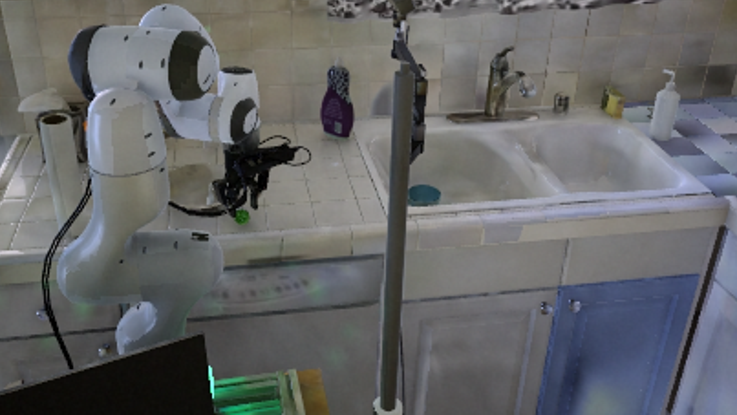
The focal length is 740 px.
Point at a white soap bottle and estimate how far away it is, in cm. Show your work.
Position in the image: (661, 110)
Endpoints: (658, 140), (673, 71)
Size in pixels = √((673 − 658)² + (140 − 71)²) = 71 px
Actual size ≈ 20.3 cm
Distance from the camera = focal length × actual size / size in pixels = 740 × 20.3 / 71 = 211.6 cm
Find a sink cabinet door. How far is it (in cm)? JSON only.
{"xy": [620, 357], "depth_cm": 203.4}
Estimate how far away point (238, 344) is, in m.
1.763
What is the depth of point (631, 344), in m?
2.019
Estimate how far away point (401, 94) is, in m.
1.081
